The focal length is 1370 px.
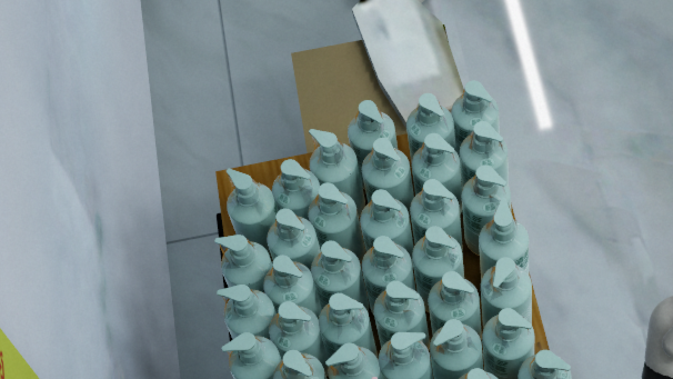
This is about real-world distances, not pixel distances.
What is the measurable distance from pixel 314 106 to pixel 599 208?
27.52 inches

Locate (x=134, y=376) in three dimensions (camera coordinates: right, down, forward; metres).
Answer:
(-0.366, 0.339, 2.493)

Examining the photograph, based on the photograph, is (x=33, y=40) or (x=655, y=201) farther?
(x=655, y=201)

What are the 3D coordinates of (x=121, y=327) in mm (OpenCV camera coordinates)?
(-385, 247, 2461)

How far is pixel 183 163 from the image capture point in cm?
328.3

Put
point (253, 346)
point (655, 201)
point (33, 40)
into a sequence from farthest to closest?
point (655, 201) > point (33, 40) > point (253, 346)

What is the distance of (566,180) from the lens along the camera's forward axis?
3.133 m

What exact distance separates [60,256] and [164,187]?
45.58 inches

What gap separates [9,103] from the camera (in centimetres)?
197.8

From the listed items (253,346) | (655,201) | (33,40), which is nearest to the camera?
(253,346)

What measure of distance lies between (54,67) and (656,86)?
5.015 feet

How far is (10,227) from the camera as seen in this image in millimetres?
1849

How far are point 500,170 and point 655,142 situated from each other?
989 mm

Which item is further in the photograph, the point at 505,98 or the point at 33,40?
the point at 505,98

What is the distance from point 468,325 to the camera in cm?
215.8

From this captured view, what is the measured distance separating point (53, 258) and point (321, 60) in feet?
3.497

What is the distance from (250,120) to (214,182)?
18.8cm

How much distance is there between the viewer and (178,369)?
9.807 feet

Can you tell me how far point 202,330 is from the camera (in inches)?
119.96

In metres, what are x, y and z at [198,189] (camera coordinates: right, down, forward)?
(-0.326, 0.000, 3.241)

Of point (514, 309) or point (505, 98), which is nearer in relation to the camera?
point (514, 309)

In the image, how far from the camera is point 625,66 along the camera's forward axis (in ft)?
10.750

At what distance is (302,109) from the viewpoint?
2912mm
